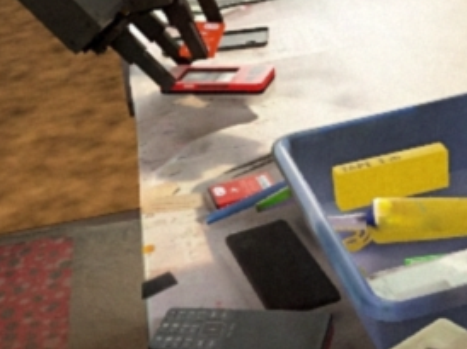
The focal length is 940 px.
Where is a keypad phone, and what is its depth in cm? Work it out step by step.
Location: (265, 329)
Opposite edges: (155, 335), (330, 343)
Apparent size = sqrt((330 - 155)^2 + (343 - 335)^2) = 175 px
Physical size ≈ 11.4 cm
Distance from the camera = focal length * physical size / apparent size = 940 * 11.4 / 175 = 61.2 cm
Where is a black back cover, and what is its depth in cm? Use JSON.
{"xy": [300, 285], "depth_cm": 64.2}
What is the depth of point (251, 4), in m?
1.157
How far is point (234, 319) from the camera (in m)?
0.609
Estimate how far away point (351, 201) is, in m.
0.718
